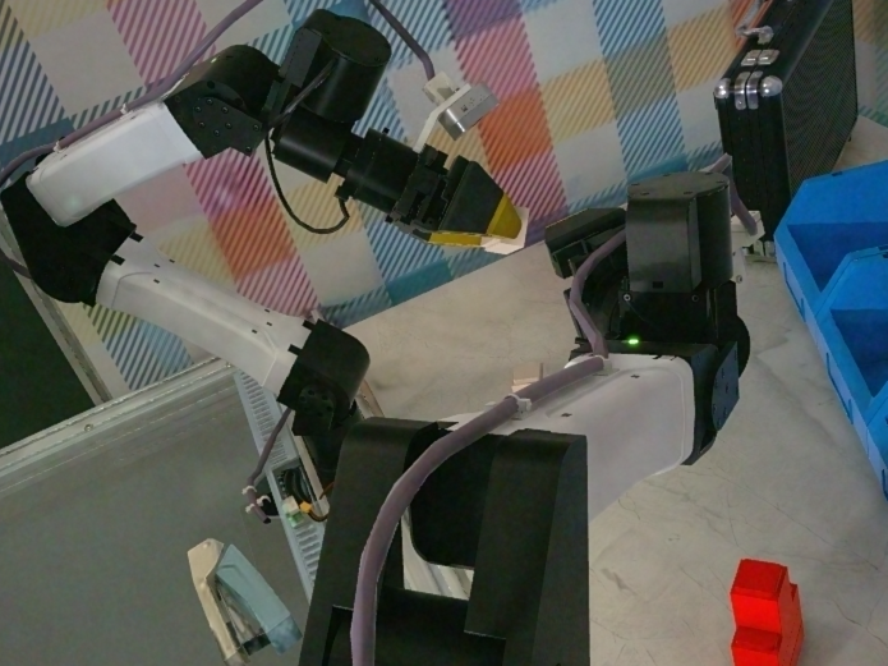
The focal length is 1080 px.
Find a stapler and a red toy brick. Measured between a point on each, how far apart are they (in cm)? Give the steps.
Stapler: pixel (234, 578), depth ~ 98.3 cm
Red toy brick: pixel (771, 610), depth ~ 72.5 cm
Gap in the image plane ~ 40.0 cm
Depth gap = 98.3 - 72.5 = 25.8 cm
Total distance = sqrt(gap in the image plane**2 + depth gap**2) = sqrt(40.0**2 + 25.8**2) = 47.6 cm
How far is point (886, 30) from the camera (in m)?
1.28
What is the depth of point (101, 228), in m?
1.01
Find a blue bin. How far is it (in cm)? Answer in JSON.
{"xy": [828, 211], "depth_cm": 107.8}
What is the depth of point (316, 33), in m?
0.79
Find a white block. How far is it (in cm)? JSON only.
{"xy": [488, 242], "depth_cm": 88.8}
